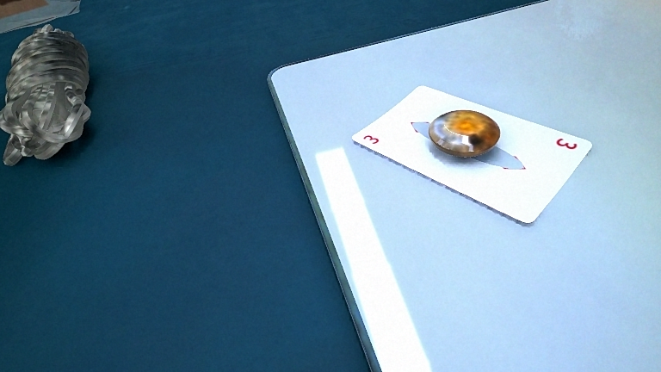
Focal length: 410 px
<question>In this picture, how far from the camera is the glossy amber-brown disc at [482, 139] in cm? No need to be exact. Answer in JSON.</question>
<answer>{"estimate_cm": 17}</answer>
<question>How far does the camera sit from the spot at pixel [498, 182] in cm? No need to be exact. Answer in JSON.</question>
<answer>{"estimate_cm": 16}</answer>
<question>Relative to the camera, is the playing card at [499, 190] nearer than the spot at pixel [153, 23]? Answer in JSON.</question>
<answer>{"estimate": true}</answer>
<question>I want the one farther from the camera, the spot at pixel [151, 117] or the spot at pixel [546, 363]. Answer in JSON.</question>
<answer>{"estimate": "spot at pixel [151, 117]"}</answer>
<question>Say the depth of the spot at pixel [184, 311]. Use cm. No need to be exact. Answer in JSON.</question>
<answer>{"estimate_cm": 15}</answer>
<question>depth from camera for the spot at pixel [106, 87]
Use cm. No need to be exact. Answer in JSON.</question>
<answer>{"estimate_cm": 28}</answer>
